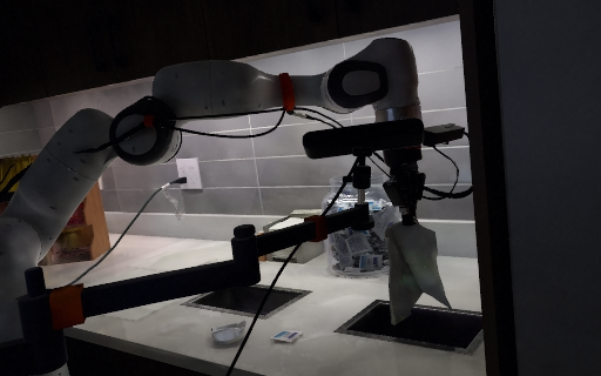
[request] how much deeper in the frame is the point at column 241, row 306 than the crumpled white cup near column 221, row 335
(in feet)
[reply] Approximately 1.2 feet.
[request] What's the camera's distance to the point at column 51, row 54? (in feet)
[reply] That's 6.3 feet.
[request] What's nearer the camera in this picture, the point at column 203, row 358 or the point at column 526, row 357?
[reply] The point at column 526, row 357, by the look of it.
[request] Please tell me the depth of the white napkin near column 417, row 270 as seen from the camera. (in feet)
[reply] Its depth is about 3.7 feet.
[request] Estimate how far from the lens the point at column 113, row 330 is. (in feet)
[reply] The point at column 113, row 330 sits about 4.2 feet away.
